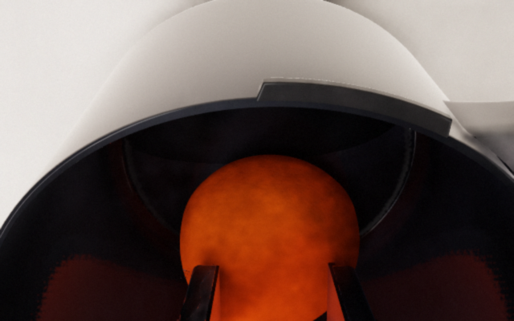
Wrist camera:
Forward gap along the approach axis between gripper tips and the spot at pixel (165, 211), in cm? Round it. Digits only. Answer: 4
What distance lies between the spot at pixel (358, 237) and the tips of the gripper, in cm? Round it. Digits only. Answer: 3
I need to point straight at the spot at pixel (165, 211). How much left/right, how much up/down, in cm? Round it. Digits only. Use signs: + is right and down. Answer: [-4, -1]
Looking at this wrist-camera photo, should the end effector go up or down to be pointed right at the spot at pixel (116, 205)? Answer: up
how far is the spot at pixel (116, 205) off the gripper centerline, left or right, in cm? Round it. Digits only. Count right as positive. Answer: -5
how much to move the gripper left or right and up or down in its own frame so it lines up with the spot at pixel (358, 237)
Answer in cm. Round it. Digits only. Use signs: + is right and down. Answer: [3, -1]
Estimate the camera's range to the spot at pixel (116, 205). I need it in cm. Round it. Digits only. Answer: 18
